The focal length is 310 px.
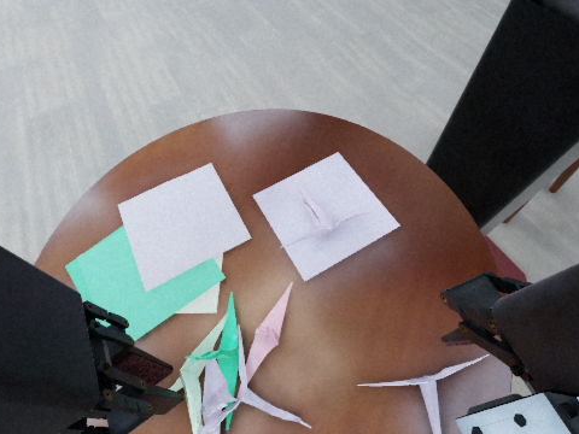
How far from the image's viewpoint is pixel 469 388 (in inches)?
12.29

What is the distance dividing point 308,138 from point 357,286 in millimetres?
242

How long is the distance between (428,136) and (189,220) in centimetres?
109.6

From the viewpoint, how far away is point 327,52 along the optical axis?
149.6 cm

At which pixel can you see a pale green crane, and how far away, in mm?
(189, 383), 316 mm

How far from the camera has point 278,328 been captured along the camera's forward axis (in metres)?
0.349

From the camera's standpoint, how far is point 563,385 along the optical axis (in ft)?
0.341

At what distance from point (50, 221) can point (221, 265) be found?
43.79 inches

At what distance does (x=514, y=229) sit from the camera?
1007 mm

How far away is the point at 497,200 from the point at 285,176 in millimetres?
336

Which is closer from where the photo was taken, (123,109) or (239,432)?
(239,432)

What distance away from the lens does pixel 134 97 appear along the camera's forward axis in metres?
1.445

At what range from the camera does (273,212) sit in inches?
16.61

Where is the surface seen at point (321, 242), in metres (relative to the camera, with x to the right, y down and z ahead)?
(0.042, 0.033, 0.396)

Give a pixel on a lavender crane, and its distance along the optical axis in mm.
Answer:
[319, 218], 394 mm

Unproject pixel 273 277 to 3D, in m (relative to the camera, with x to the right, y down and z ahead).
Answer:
(-0.020, 0.076, 0.381)

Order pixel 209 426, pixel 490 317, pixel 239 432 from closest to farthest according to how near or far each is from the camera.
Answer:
pixel 490 317 → pixel 209 426 → pixel 239 432

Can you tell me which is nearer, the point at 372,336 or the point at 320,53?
the point at 372,336

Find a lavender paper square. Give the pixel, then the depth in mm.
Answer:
[173,232], 415 mm

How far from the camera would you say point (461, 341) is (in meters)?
0.211

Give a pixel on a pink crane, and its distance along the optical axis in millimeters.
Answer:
(270, 326), 348 millimeters

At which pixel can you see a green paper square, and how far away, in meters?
(116, 256), 0.407 meters
